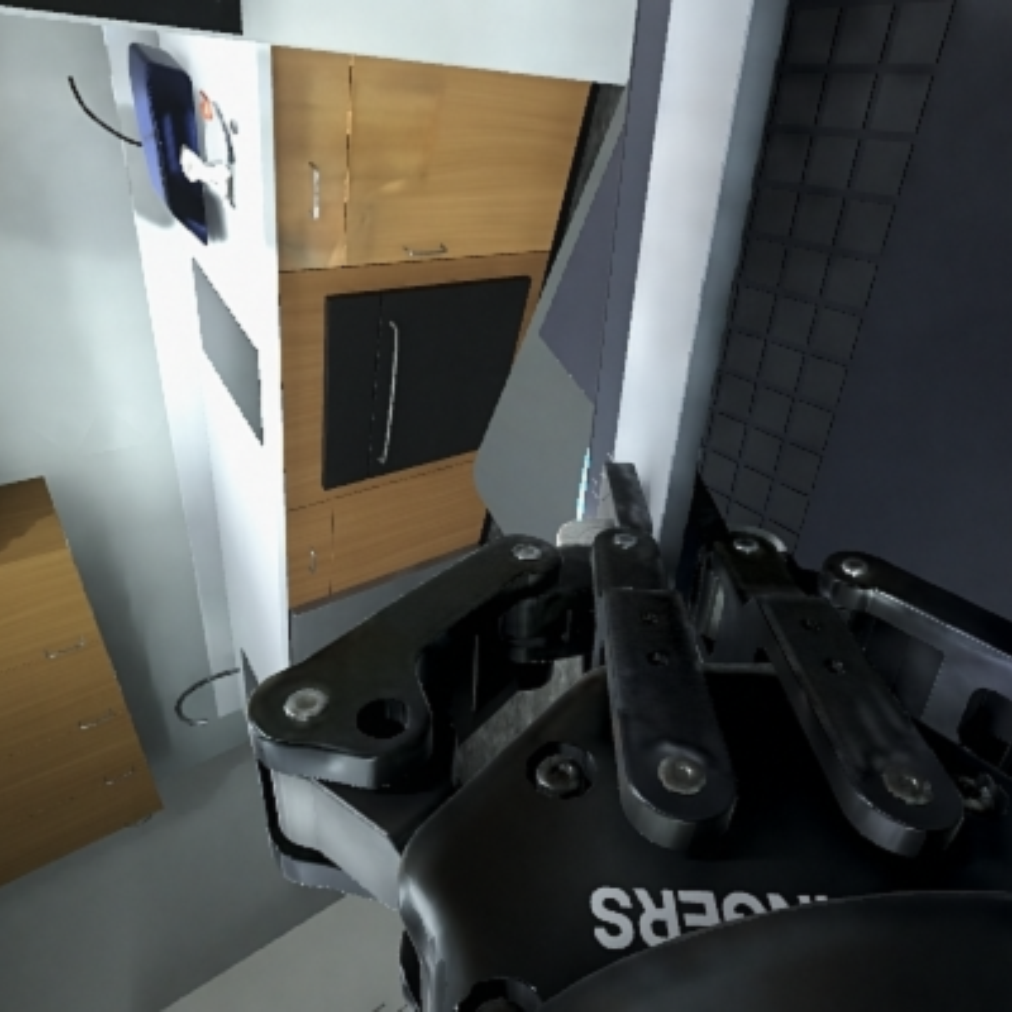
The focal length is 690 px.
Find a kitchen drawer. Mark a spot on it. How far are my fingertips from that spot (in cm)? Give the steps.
Where the fingertips would meet: pixel (643, 501), depth ≈ 17.4 cm
Kitchen drawer: pixel (320, 142), depth ≈ 135.5 cm
Ahead = object depth - fingertip depth = 135.5 - 17.4 = 118.1 cm
Right of the fingertips ≈ -46.9 cm
Down from the fingertips ≈ -71.2 cm
Total distance = √(ahead² + right² + down²) = √(118.1² + (-46.9)² + (-71.2)²) = 145.7 cm
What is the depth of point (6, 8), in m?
0.882
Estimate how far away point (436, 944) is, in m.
0.064
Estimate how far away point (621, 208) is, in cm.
33.3
